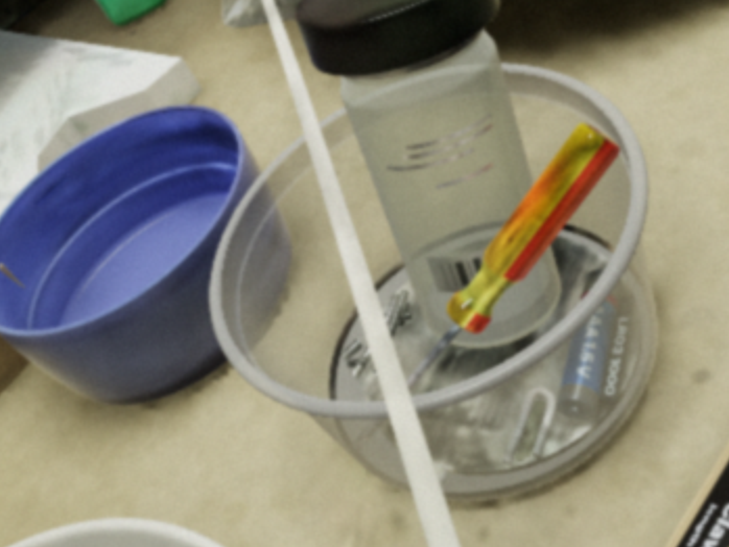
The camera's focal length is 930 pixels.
What is the distance between the camera and point (168, 42)?
Answer:
~50.0 centimetres.
Which one is closer up, point (249, 393) or the blue bowl @ (149, 193)?
Answer:
Point (249, 393).
At what distance from the camera does point (151, 65) appear?
Answer:
~44.1 centimetres.
Next: point (709, 284) or point (88, 270), which is closer to the camera?
Answer:
Point (709, 284).
camera to point (212, 353) distance pls
Answer:
~30.9 centimetres.
